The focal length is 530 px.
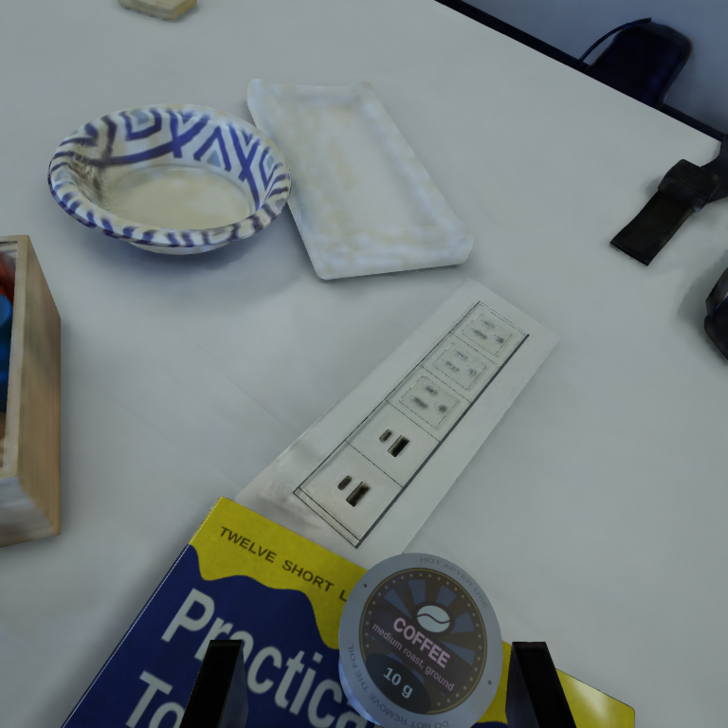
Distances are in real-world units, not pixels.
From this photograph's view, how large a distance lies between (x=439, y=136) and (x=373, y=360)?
0.960 feet

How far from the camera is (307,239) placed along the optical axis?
369mm

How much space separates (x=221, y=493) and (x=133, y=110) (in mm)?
285

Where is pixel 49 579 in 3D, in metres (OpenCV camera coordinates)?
(-0.136, 0.093, 0.229)

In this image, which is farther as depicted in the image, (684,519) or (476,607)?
(684,519)

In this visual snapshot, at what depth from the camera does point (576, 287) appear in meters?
0.418

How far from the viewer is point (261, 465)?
0.279m

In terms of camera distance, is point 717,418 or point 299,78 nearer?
point 717,418

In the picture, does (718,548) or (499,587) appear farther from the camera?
(718,548)

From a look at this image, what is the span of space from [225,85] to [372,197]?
0.210m

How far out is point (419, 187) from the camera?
417mm

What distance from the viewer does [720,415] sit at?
1.198 ft

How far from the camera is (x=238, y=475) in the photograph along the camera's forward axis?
273 mm

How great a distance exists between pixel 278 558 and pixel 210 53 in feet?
1.676

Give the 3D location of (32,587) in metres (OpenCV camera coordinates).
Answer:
(-0.141, 0.095, 0.226)

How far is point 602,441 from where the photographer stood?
33.2 centimetres

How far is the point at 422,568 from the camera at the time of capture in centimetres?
17.3
